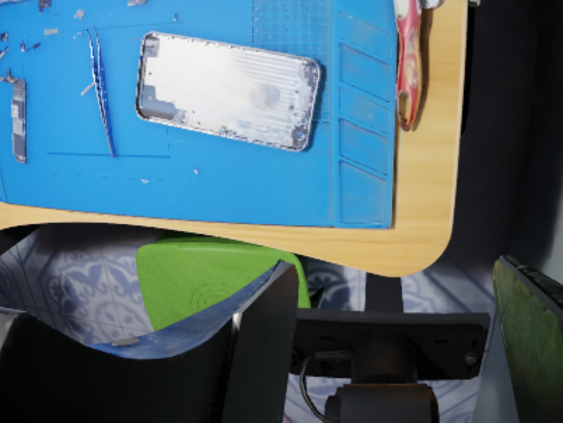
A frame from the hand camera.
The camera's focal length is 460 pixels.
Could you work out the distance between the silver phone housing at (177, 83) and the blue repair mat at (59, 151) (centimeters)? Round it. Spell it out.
sixteen centimetres
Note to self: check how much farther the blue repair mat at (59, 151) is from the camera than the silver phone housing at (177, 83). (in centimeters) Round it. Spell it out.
six centimetres
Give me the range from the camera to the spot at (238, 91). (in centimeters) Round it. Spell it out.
thirty-six centimetres
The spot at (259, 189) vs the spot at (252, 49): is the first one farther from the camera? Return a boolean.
true
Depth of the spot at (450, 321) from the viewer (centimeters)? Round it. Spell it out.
forty-two centimetres
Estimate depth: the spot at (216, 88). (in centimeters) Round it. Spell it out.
thirty-seven centimetres
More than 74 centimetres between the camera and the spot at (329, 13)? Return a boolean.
false
